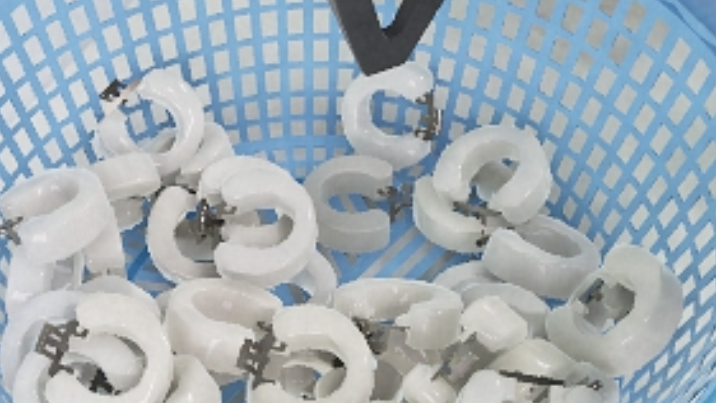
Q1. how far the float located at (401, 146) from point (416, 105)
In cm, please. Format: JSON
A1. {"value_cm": 2.3}

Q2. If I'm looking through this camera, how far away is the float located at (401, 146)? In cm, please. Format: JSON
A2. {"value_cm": 44.0}

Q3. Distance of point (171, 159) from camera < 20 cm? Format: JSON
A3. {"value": false}

